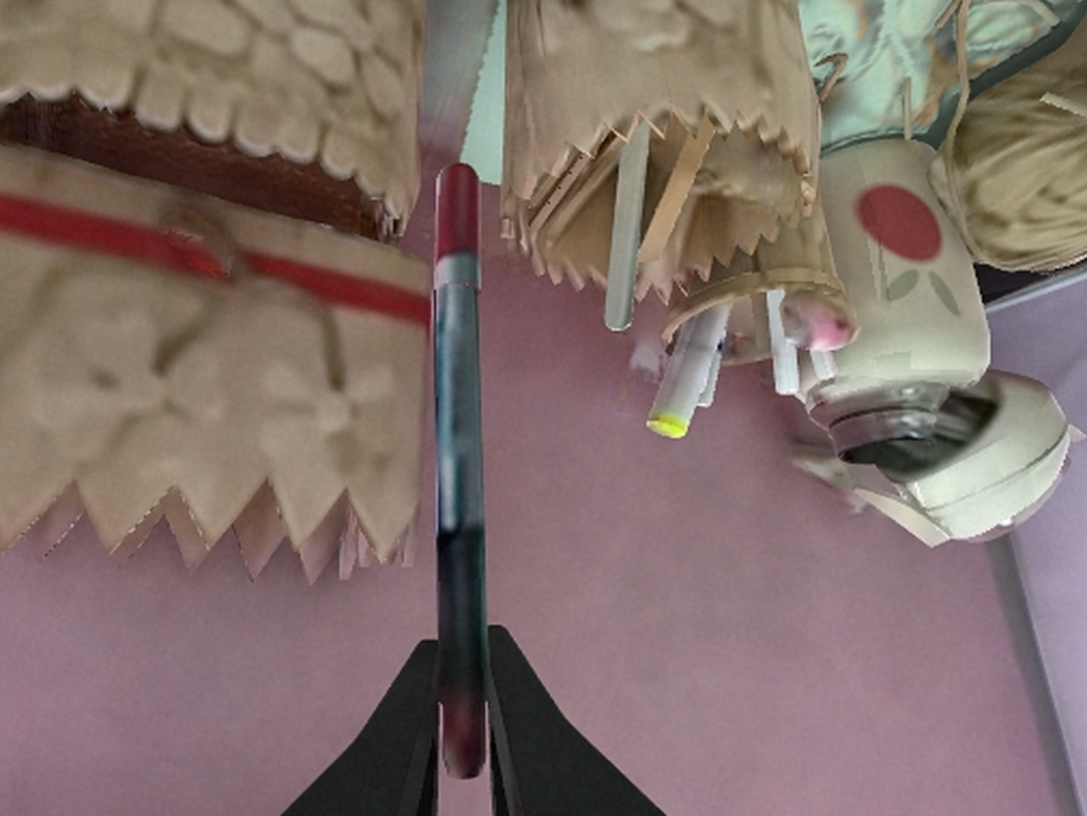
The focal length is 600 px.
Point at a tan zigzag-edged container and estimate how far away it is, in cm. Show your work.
Pixel: (278, 379)
Edges: (105, 551), (195, 191)
Size in pixels = √((195 − 105)² + (551 − 191)²) = 371 px
Actual size ≈ 8.9 cm
Distance = focal length × actual size ÷ size in pixels = 600 × 8.9 ÷ 371 = 14.4 cm
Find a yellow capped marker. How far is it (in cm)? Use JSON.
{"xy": [667, 406], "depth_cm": 24.8}
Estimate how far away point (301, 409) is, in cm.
15.1
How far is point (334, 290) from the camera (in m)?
0.162
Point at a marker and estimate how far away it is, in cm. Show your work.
Pixel: (456, 606)
Edges: (458, 283), (463, 779)
Size in pixels = √((463 − 458)² + (779 − 283)²) = 496 px
Actual size ≈ 9.0 cm
Distance = focal length × actual size ÷ size in pixels = 600 × 9.0 ÷ 496 = 10.9 cm
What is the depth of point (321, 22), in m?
0.151
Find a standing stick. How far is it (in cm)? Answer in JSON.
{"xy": [675, 202], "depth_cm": 22.1}
